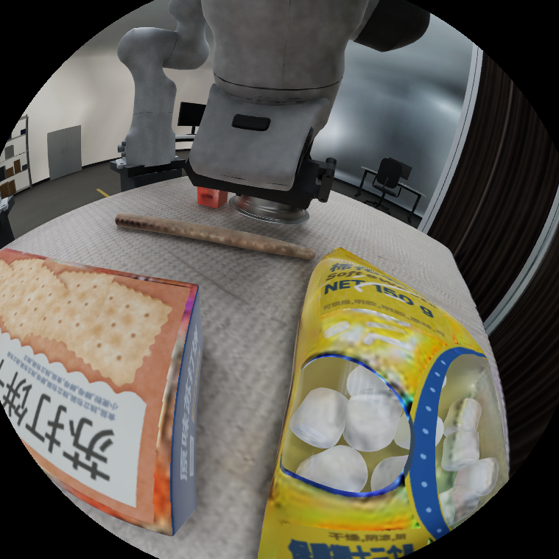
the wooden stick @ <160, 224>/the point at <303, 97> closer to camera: The point at <303, 97>.
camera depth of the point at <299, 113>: 93 millimetres.
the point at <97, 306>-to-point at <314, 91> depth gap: 21 millimetres.
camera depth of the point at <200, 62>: 313 millimetres.
